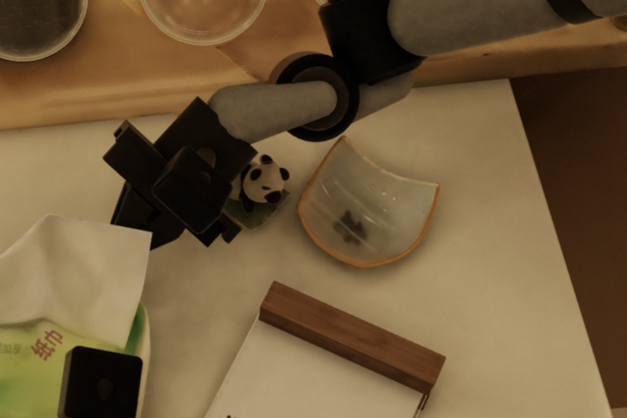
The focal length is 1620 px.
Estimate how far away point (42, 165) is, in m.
1.199
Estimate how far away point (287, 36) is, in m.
1.240
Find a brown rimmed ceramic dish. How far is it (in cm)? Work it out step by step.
Pixel: (344, 183)
Endpoints: (309, 181), (421, 238)
Size in pixels = sqrt((421 - 309)**2 + (238 - 181)**2) = 126 px
True size ~ 9.4 cm
Distance from the camera = focal length * true size / size in pixels = 1620 * 9.4 / 126 = 120.9 cm
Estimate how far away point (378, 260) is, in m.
1.162
